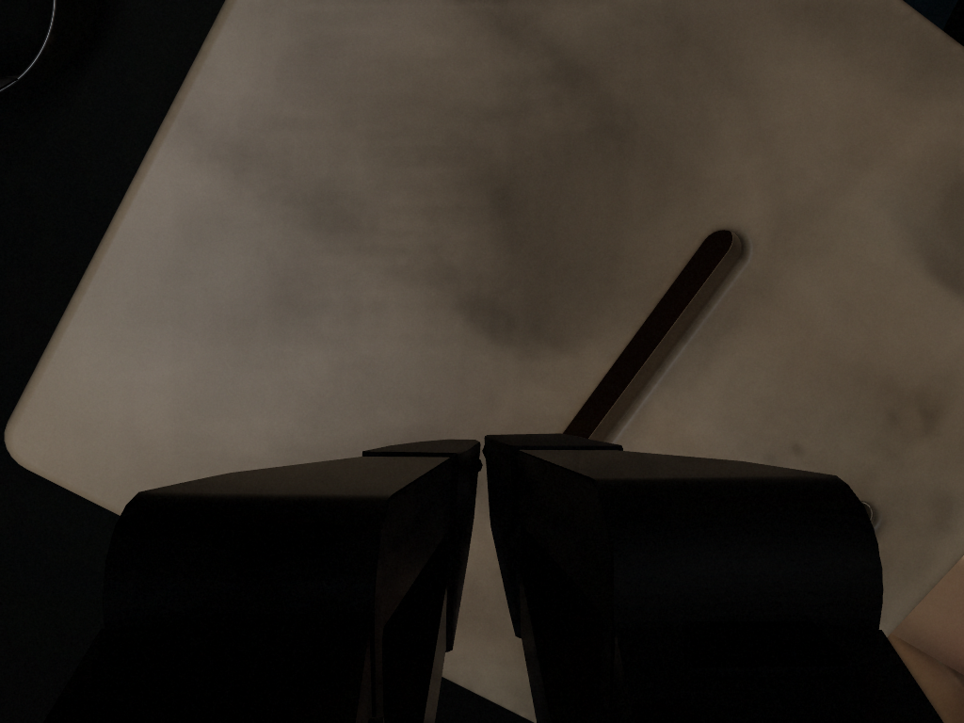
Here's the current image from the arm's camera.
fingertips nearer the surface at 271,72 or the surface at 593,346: the surface at 593,346
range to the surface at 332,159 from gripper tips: 55 millimeters
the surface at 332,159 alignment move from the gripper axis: left by 25 millimeters / up by 37 millimeters
